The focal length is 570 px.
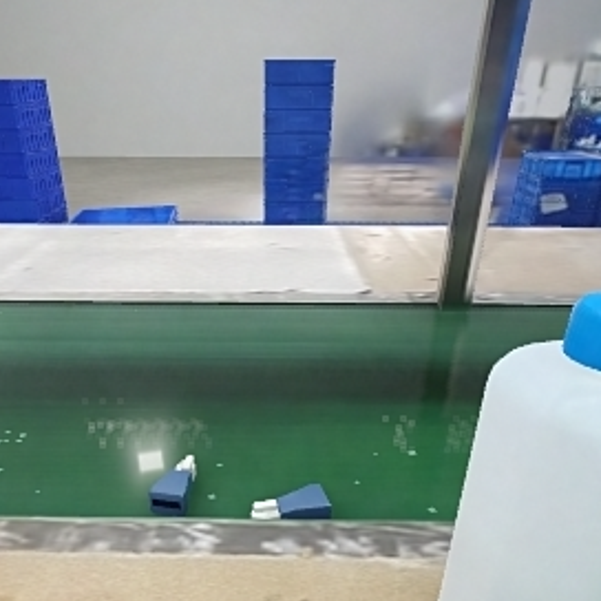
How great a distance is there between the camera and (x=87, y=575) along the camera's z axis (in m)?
0.29

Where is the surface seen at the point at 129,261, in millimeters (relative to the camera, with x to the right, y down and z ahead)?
(-265, -46, 876)

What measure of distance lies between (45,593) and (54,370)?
0.984 feet

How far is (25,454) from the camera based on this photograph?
16.06 inches

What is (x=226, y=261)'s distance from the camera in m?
0.89

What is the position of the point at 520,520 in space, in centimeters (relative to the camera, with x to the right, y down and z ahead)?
(7.6, 7.9, 19.4)

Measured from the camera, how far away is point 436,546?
0.32m

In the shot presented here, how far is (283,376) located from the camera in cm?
54.3

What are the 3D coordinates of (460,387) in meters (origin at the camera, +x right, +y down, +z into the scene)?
(0.145, 0.089, 0.534)

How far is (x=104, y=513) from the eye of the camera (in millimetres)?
349

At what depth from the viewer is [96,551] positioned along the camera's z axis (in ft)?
0.99

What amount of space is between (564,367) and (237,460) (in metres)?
0.27

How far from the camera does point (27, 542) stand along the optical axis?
30.7cm

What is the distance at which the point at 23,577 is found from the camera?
0.28 m
